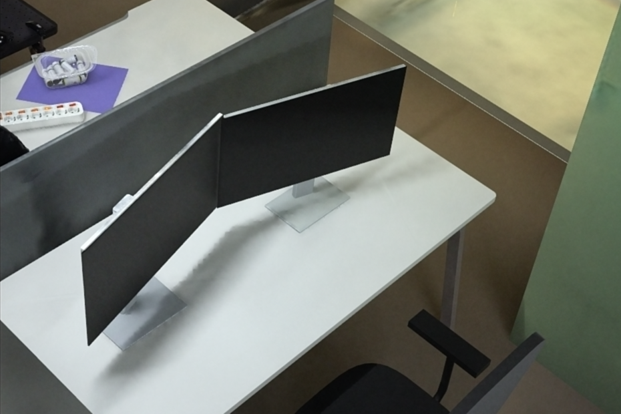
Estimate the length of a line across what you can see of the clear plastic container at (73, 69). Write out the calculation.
Real span: about 21.6 cm
Edge pixels: (37, 72), (96, 61)
Span in the image = sqrt((96 - 37)^2 + (72 - 61)^2) = 60 px
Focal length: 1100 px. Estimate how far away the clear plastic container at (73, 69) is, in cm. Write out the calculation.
Depth = focal length * real span / span in the image = 1100 * 21.6 / 60 = 396.0 cm
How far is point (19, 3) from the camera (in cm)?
416.5
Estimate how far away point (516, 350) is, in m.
2.724
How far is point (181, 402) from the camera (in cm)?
297.1
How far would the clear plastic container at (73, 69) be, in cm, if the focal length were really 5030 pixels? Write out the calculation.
Depth = focal length * real span / span in the image = 5030 * 21.6 / 60 = 1810.8 cm
